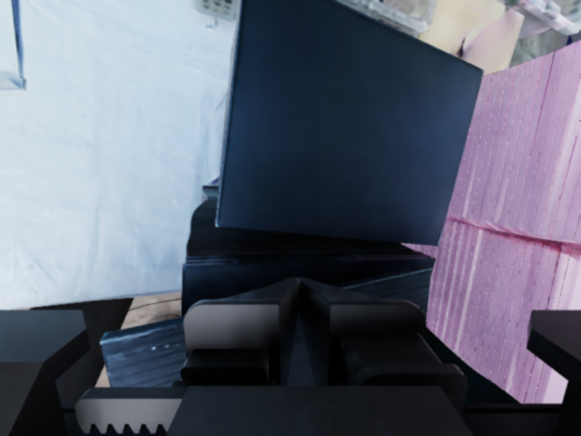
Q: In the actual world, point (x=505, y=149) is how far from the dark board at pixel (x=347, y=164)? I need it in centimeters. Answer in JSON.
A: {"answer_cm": 17.9}
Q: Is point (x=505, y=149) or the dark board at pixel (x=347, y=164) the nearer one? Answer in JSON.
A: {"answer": "dark board at pixel (x=347, y=164)"}
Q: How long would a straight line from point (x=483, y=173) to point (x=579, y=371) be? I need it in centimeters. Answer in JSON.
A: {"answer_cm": 26.7}
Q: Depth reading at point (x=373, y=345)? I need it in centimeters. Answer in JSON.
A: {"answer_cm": 6.7}
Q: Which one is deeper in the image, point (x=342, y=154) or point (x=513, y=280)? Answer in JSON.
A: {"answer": "point (x=513, y=280)"}
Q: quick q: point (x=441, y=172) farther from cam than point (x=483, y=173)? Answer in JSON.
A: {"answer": false}
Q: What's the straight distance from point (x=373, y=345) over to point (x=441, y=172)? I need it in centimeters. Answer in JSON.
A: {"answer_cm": 20.2}
